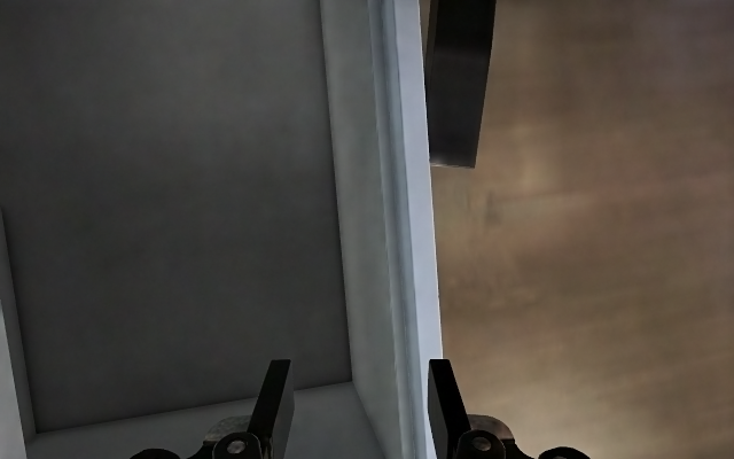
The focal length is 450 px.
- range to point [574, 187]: 72 cm
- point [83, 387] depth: 47 cm
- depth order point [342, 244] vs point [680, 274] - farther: point [680, 274]
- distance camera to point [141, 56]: 46 cm
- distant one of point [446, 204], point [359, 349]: point [446, 204]
